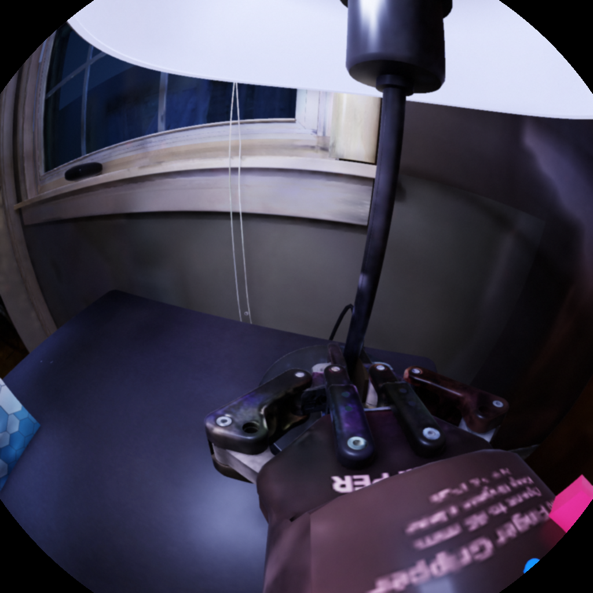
Answer this for the image: pixel x=491, y=352 closer to the camera than pixel x=178, y=332? Reply YES or NO. NO
From where this photo was taken, how far away is pixel x=273, y=150? Answer in centimetres. The camera sees pixel x=273, y=150 at a depth of 31.9 centimeters.
Camera distance of pixel x=126, y=518? Answer in centimetres. The distance from the camera to pixel x=126, y=518 is 8.7 centimeters.
distance camera pixel x=336, y=116
Answer in centimetres. In this image, the depth of pixel x=336, y=116 is roughly 23.5 centimeters.
What distance separates pixel x=349, y=158 from the camera? Answer in centimetres. Along the camera's viewing axis, pixel x=349, y=158 is 25.5 centimeters out.
What depth does the camera see pixel x=330, y=193 at? Answer in centimetres. In camera coordinates, pixel x=330, y=193 has a depth of 28.4 centimeters.
What is the direct line distance between pixel x=126, y=518 and pixel x=178, y=332? Answer in centimetres. The real-world distance between pixel x=126, y=518 and pixel x=178, y=332 is approximately 20.4 centimeters.
